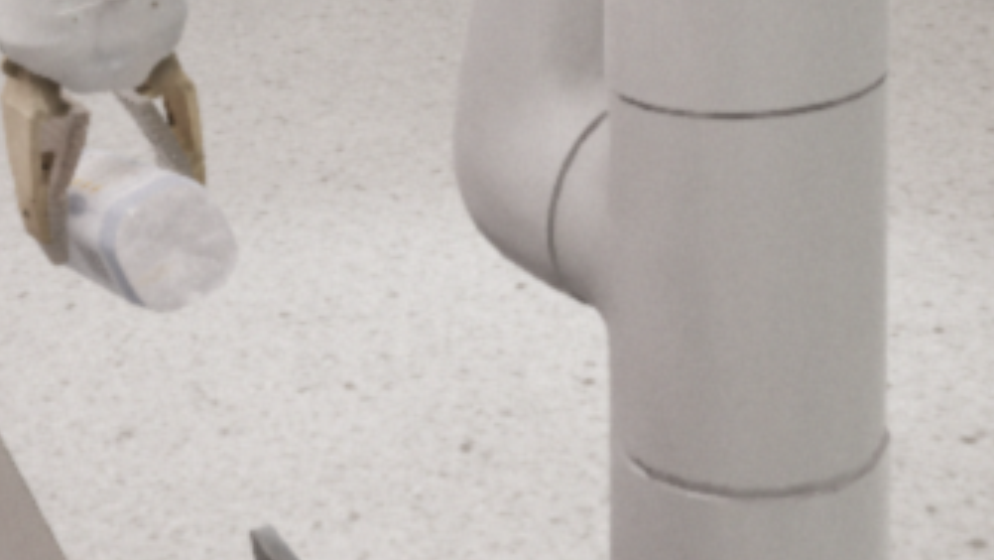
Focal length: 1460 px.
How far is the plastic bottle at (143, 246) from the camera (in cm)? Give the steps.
Real span ≈ 6.6 cm
Edges: (126, 300), (169, 171)
Span in the image = sqrt((169 - 126)^2 + (300 - 171)^2) = 136 px
Depth = focal length * real span / span in the image = 1460 * 6.6 / 136 = 70.9 cm
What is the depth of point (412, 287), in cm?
244.1
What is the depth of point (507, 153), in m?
0.858
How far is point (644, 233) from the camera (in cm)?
75.4
